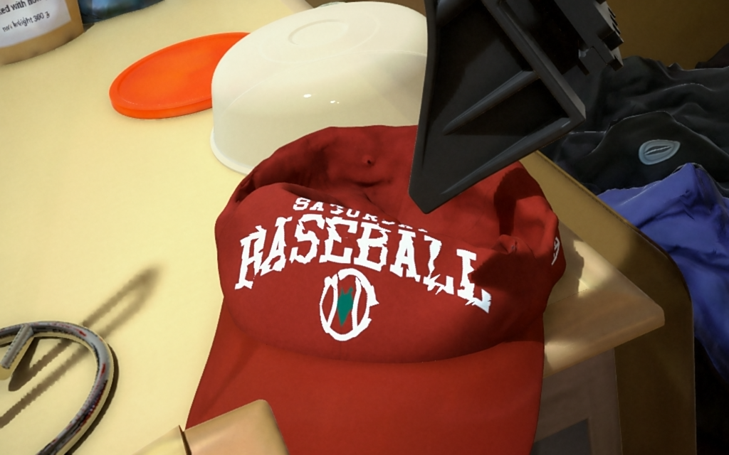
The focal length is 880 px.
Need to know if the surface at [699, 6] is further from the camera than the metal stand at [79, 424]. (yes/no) Yes.
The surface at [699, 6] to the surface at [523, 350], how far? That's roughly 88.7 centimeters.
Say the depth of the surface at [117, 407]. About 45.3 centimeters.
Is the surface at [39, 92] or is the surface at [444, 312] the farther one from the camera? That would be the surface at [39, 92].
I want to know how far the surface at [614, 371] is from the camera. About 48.2 centimeters.
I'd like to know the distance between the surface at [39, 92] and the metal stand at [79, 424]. That's roughly 51.0 centimeters.
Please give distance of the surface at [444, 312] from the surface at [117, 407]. I get 18.2 centimeters.
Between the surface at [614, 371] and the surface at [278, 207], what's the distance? Roughly 20.6 centimeters.
